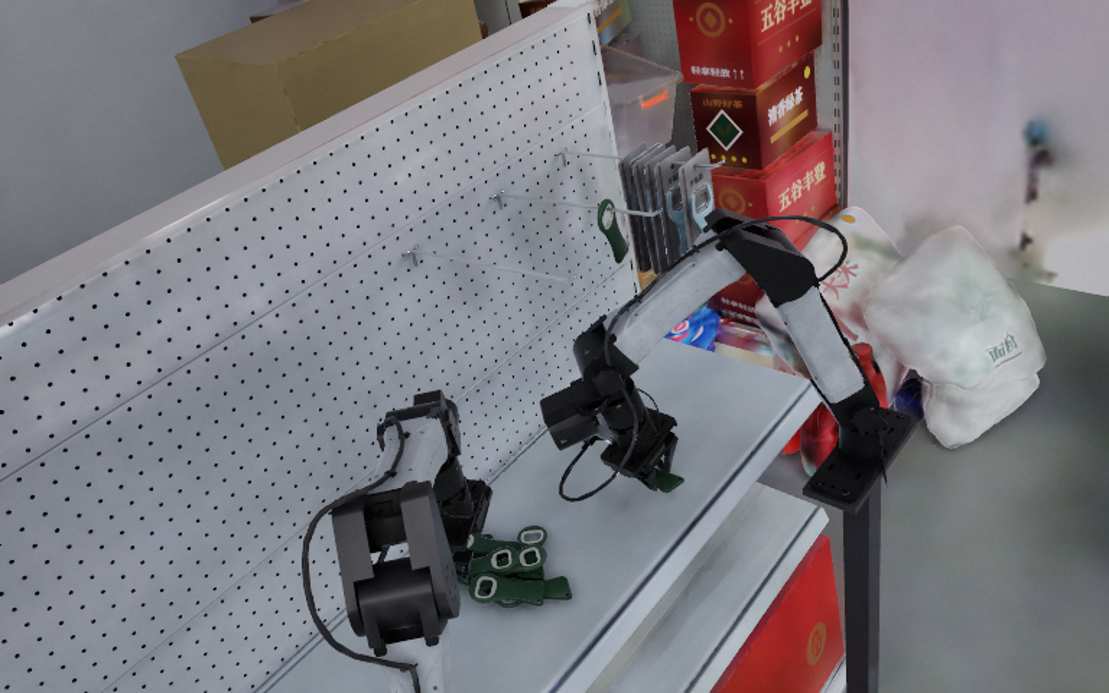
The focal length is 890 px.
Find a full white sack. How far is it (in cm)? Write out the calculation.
Location: (958, 308)
Endpoints: (909, 252), (1006, 415)
Apparent size = √((1006 − 909)² + (415 − 252)²) = 190 px
Physical size ≈ 54.0 cm
Depth = focal length × physical size ÷ apparent size = 890 × 54.0 ÷ 190 = 252.9 cm
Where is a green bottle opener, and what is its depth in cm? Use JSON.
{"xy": [487, 560], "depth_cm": 126.6}
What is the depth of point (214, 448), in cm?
106.6
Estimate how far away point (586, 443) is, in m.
1.280
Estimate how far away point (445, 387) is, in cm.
133.4
